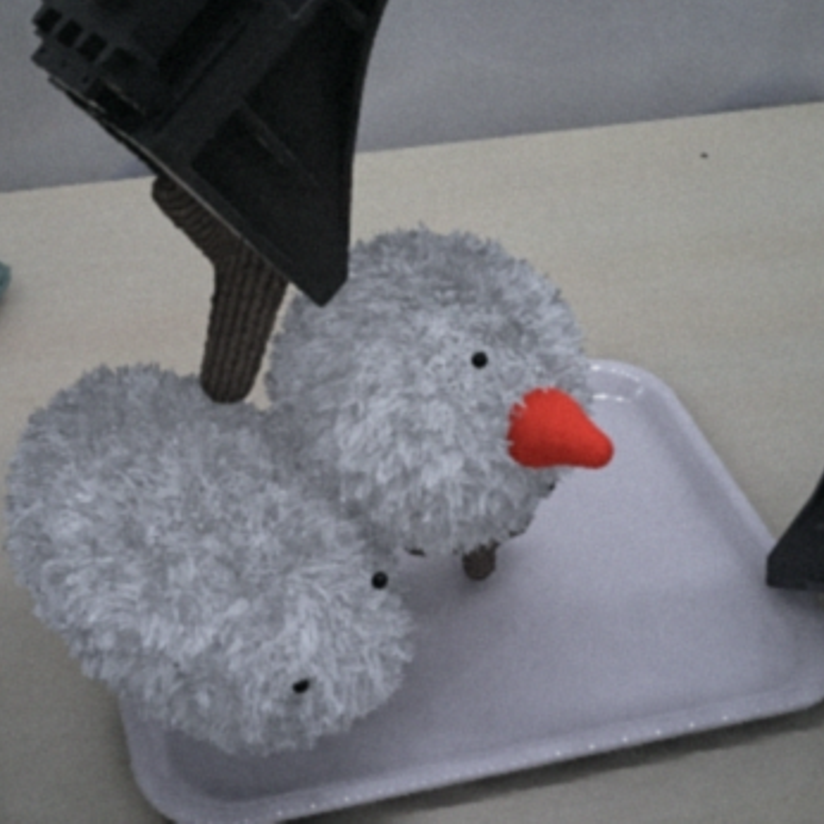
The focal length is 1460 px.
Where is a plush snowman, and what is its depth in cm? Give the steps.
Pixel: (391, 382)
Edge pixels: (164, 728), (430, 229)
Size in pixels = sqrt((430 - 164)^2 + (728 - 229)^2) = 565 px
Actual size: about 17.6 cm
Depth = focal length * actual size / size in pixels = 1460 * 17.6 / 565 = 45.5 cm
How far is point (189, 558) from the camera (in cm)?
41.5
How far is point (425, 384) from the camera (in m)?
0.434
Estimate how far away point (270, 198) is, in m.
0.403
